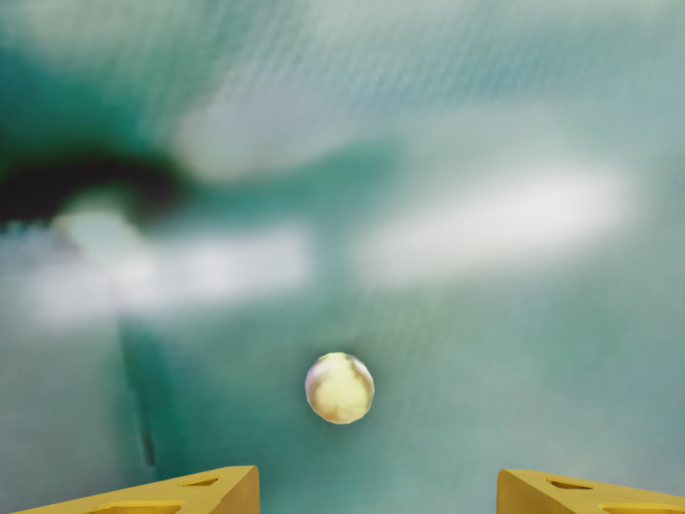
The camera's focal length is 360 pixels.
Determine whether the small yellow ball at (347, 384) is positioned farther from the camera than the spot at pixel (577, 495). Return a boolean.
True

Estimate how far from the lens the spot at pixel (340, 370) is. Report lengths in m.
Approx. 0.101 meters.

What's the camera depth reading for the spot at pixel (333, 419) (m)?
Approx. 0.098 meters.

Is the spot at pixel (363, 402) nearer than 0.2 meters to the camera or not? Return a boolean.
True

